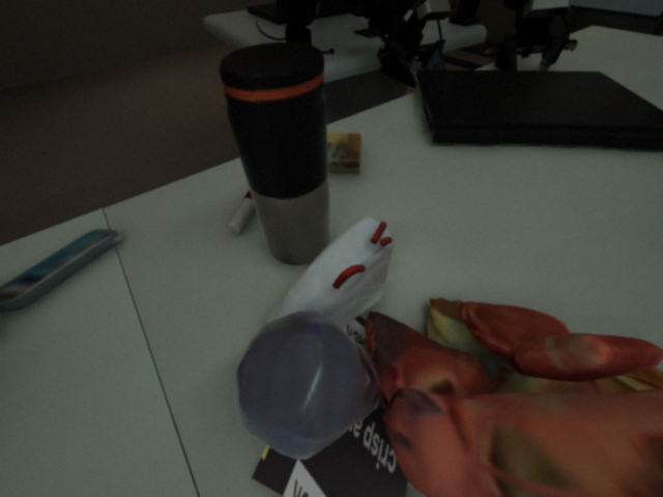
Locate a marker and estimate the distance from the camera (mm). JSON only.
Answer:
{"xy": [240, 215], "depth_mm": 325}

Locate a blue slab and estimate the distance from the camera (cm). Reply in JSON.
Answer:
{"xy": [36, 285], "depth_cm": 26.8}

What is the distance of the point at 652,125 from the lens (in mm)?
410

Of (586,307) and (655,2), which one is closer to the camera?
(586,307)

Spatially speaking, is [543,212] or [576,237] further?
[543,212]

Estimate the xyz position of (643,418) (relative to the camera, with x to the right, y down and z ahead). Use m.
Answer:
(0.105, 0.057, 0.096)

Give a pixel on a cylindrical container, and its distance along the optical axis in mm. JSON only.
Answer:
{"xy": [290, 152], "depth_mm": 196}

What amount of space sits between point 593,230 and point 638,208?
0.269 feet

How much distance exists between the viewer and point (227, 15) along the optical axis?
1078 mm

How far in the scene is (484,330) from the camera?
0.180 meters

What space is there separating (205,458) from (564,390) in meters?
0.245

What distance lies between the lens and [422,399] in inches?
5.43

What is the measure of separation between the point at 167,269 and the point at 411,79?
569mm

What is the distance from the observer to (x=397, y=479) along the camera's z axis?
179 millimetres

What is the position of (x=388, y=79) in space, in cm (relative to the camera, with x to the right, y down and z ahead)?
(20.0, -58.8, 98.9)

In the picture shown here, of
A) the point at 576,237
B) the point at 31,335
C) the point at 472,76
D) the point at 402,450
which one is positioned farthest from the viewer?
the point at 472,76

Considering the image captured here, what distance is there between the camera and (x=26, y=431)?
0.203 meters

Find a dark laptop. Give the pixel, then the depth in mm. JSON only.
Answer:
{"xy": [495, 115], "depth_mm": 442}

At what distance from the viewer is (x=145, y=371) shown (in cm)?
22.8

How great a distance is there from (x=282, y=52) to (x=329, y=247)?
134 mm

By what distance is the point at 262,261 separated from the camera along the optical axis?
0.300 metres
